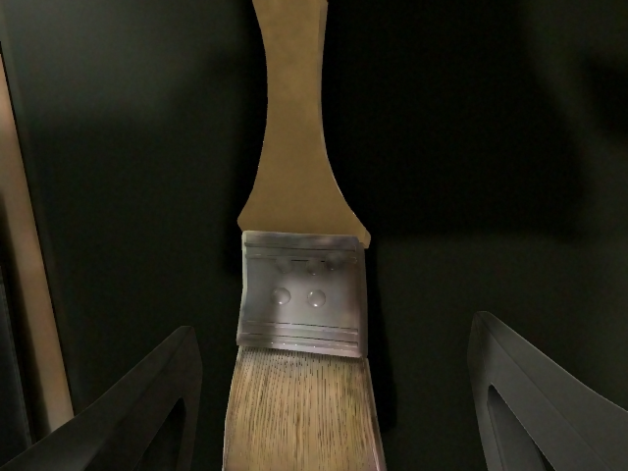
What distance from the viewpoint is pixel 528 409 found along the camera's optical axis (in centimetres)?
8.1

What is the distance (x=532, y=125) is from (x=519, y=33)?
0.028 meters

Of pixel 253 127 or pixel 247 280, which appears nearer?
pixel 247 280

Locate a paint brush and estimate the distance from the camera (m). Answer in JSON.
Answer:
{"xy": [296, 226], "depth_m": 0.138}

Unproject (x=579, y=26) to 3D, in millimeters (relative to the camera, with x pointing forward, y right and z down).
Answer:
(156, 79, -62)

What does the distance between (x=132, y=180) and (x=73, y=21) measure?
54mm

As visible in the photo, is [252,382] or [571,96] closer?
[252,382]

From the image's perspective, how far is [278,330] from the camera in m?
0.132

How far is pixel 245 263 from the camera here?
0.135 m

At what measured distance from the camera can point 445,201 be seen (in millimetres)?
150

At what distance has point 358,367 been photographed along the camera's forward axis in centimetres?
13.2

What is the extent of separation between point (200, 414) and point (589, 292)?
0.113 meters

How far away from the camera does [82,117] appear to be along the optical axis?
15.6 cm

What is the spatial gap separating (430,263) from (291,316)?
0.142 feet

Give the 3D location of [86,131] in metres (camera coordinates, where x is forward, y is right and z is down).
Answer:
(0.156, -0.067, -0.031)

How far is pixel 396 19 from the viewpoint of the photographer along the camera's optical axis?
0.157 meters

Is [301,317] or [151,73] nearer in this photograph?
[301,317]

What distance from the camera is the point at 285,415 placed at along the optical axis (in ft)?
0.430
